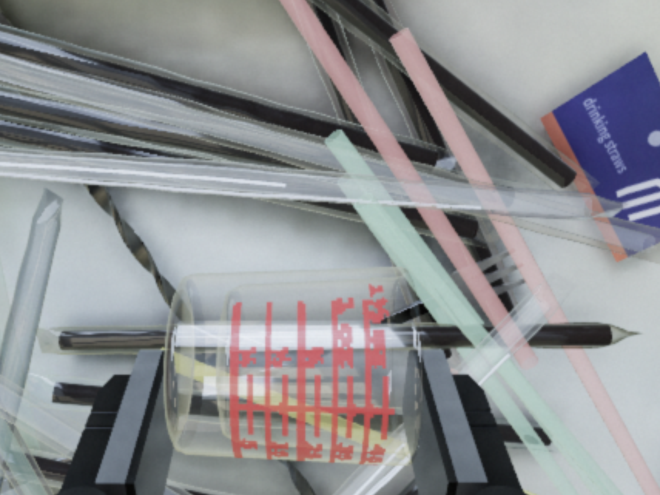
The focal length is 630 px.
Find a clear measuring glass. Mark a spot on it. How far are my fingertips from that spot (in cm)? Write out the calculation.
Where the fingertips would meet: at (290, 391), depth ≈ 14.0 cm
Clear measuring glass: at (247, 344), depth ≈ 12.7 cm
Ahead = object depth − fingertip depth = 12.7 − 14.0 = -1.3 cm
Right of the fingertips ≈ -0.9 cm
Down from the fingertips ≈ -1.3 cm
Total distance = √(ahead² + right² + down²) = √((-1.3)² + (-0.9)² + (-1.3)²) = 2.0 cm
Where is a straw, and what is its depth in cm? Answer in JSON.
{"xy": [181, 122], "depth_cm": 17.9}
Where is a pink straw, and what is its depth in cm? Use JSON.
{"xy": [387, 147], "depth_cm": 17.4}
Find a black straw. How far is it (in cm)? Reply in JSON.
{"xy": [19, 43], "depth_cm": 17.4}
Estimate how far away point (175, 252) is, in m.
0.210
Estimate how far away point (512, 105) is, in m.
0.197
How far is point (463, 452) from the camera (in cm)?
11.1
